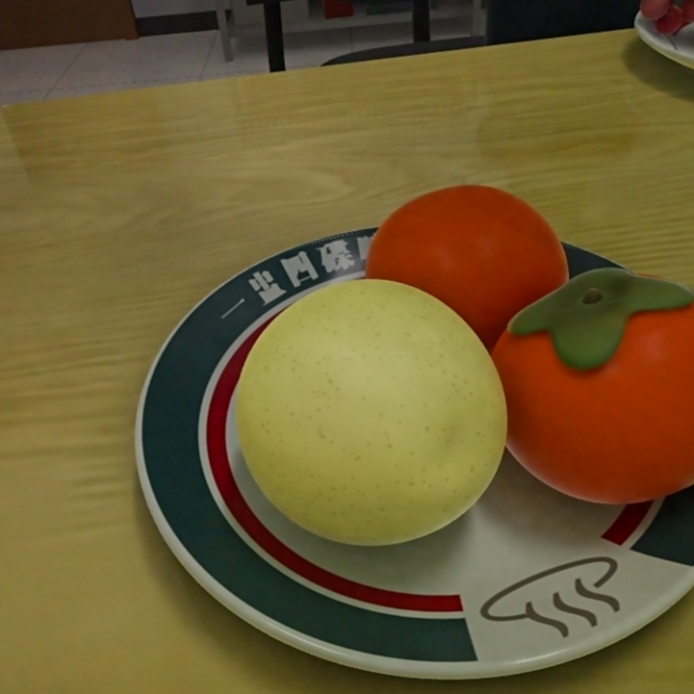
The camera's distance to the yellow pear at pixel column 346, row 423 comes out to 16.1 centimetres.
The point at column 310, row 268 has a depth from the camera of 29.8 centimetres.
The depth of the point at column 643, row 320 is 18.0 centimetres.
